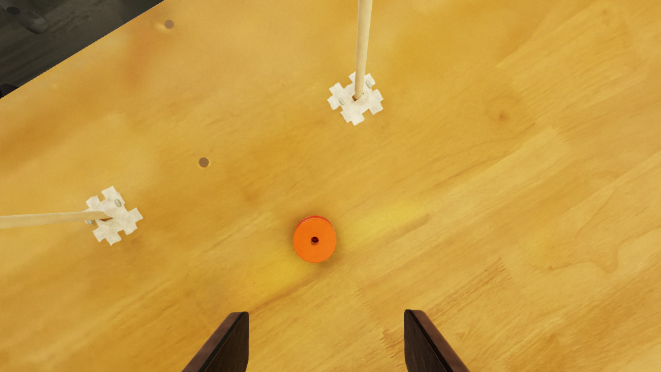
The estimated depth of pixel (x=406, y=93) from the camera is 19.5 centimeters.
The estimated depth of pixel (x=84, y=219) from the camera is 16.8 centimeters.
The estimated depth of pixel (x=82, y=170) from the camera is 19.1 centimeters.
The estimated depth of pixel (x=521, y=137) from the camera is 19.5 centimeters.
